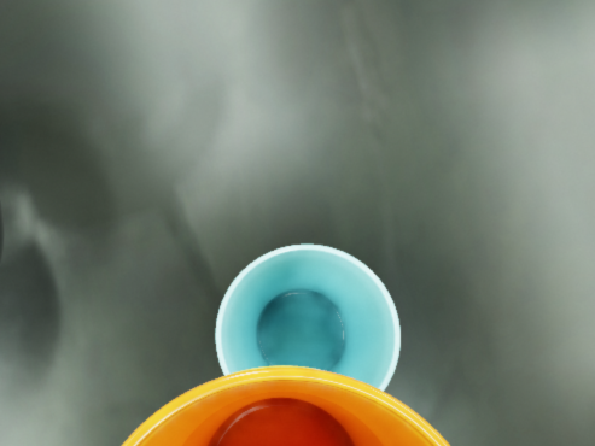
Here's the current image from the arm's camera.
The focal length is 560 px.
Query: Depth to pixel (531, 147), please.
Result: 13.4 inches
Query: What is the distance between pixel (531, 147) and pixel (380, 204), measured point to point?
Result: 3.7 inches
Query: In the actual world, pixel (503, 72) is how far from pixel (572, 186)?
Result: 3.1 inches
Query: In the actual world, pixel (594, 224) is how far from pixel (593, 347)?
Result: 2.8 inches
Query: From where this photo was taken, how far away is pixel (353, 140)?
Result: 13.4 inches
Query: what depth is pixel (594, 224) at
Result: 13.1 inches
